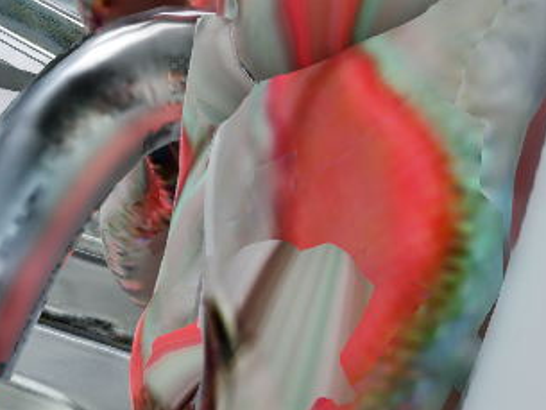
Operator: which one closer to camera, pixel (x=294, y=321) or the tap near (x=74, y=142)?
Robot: pixel (x=294, y=321)
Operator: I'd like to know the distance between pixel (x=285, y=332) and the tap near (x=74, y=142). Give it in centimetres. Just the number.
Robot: 5
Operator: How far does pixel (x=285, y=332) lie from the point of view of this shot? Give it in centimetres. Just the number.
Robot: 11
